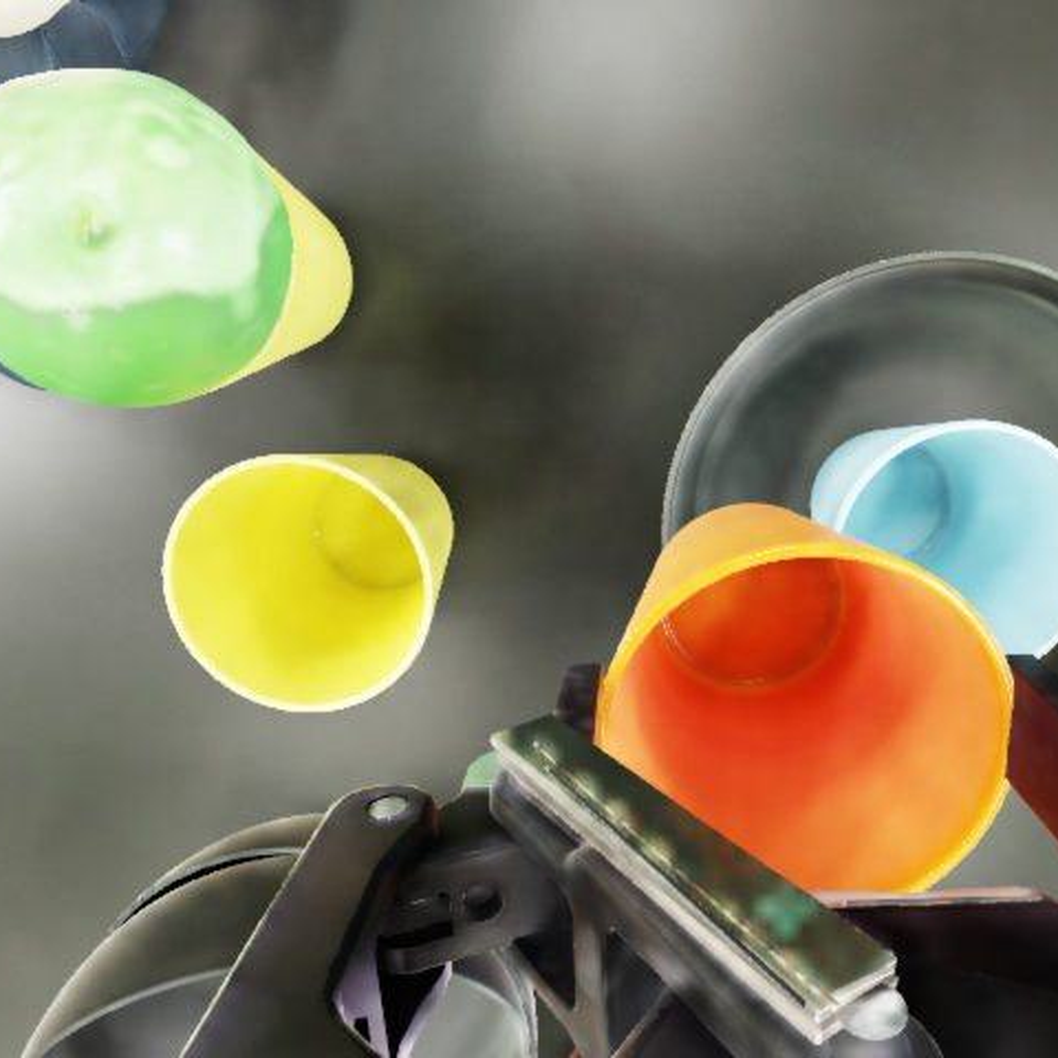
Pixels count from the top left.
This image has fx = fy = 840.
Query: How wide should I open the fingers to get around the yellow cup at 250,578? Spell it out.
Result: Eighty millimetres.
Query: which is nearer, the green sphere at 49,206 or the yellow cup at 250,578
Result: The green sphere.
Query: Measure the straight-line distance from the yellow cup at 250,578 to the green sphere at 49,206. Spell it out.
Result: One hundred thirty-three millimetres.
